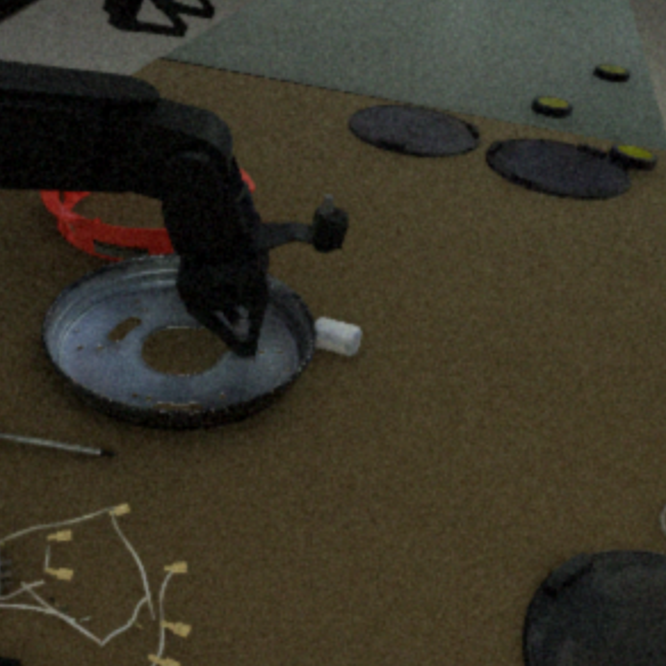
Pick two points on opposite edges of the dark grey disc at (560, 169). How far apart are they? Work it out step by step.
Physical size: about 20.6 cm
Endpoints: (485, 160), (629, 178)
Size in pixels = sqrt((629 - 485)^2 + (178 - 160)^2) = 145 px
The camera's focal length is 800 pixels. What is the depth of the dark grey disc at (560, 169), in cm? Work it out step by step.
Distance from the camera = focal length * physical size / size in pixels = 800 * 20.6 / 145 = 113.7 cm
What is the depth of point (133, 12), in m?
0.92
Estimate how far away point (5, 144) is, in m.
0.52
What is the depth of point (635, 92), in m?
1.52
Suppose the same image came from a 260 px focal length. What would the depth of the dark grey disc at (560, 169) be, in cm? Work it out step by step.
Distance from the camera = focal length * physical size / size in pixels = 260 * 20.6 / 145 = 36.9 cm
